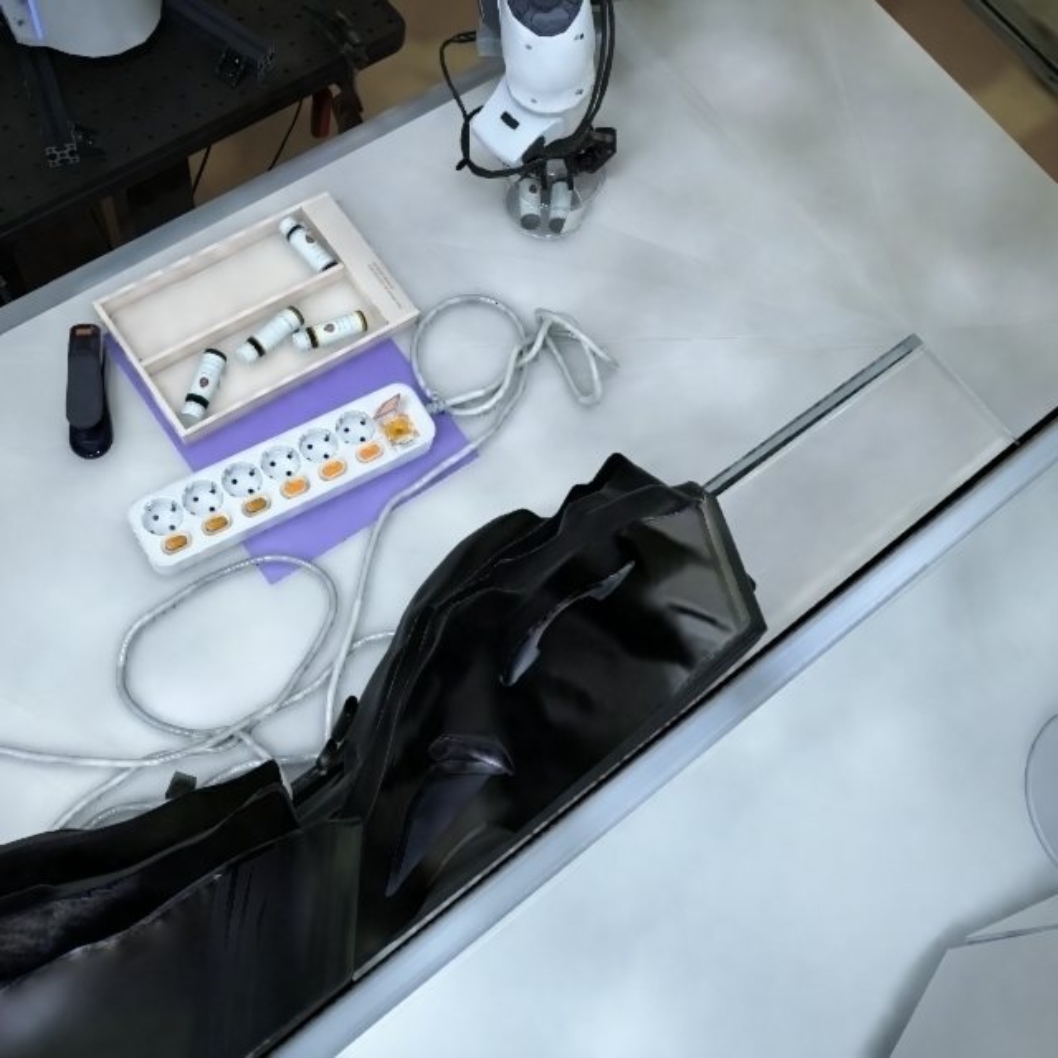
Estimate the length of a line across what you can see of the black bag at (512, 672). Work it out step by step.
Physical size ≈ 37.6 cm
Edges: (339, 813), (720, 505)
Size in the image = √((720 - 339)² + (813 - 505)²) = 490 px
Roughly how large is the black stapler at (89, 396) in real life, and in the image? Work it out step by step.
Physical size ≈ 13.7 cm
Edges: (89, 324), (89, 459)
Size in the image = 459 - 324 = 135 px
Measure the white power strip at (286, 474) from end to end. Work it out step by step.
Physical size ≈ 34.1 cm
Edges: (140, 543), (444, 401)
Size in the image = √((444 - 140)² + (543 - 401)²) = 336 px
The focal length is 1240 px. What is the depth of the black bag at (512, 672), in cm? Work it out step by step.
Depth = focal length · physical size / size in the image = 1240 · 37.6 / 490 = 95.2 cm
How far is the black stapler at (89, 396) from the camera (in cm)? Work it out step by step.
Depth = focal length · physical size / size in the image = 1240 · 13.7 / 135 = 125.8 cm
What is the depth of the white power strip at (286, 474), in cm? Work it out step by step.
Depth = focal length · physical size / size in the image = 1240 · 34.1 / 336 = 125.8 cm
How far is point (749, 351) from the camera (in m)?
1.43
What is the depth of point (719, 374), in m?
1.42
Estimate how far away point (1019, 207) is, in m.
1.58
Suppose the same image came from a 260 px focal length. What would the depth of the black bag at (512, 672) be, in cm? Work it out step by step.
Depth = focal length · physical size / size in the image = 260 · 37.6 / 490 = 20.0 cm
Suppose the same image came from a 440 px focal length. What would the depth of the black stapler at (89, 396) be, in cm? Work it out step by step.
Depth = focal length · physical size / size in the image = 440 · 13.7 / 135 = 44.7 cm
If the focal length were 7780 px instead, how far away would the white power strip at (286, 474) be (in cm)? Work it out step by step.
Depth = focal length · physical size / size in the image = 7780 · 34.1 / 336 = 789.6 cm
